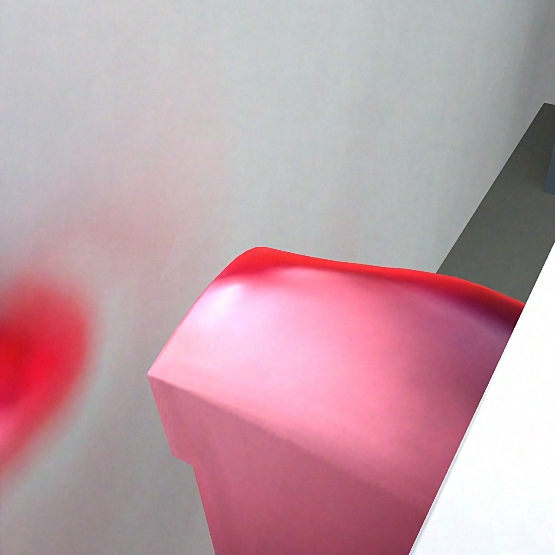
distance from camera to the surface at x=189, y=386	521 mm
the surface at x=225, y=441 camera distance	537 mm
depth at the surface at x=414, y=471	516 mm
